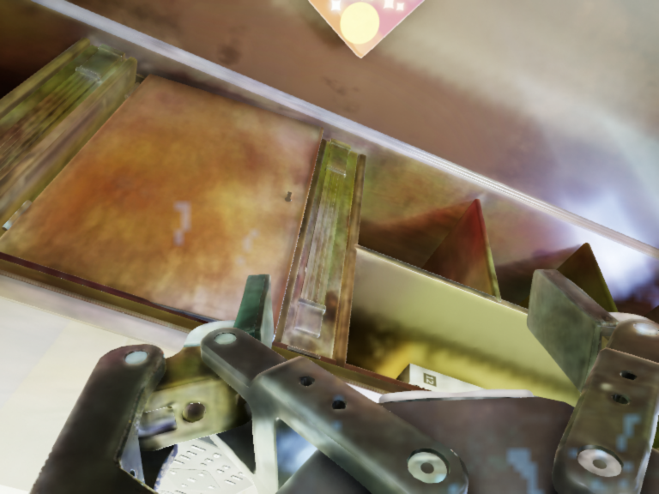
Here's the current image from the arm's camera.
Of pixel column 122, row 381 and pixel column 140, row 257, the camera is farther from pixel column 140, row 257.
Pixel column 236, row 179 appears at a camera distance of 344 millimetres.
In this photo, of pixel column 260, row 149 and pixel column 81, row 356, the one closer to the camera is pixel column 81, row 356.
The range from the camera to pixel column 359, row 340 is 414 millimetres.
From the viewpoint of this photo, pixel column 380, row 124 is 425 millimetres away.
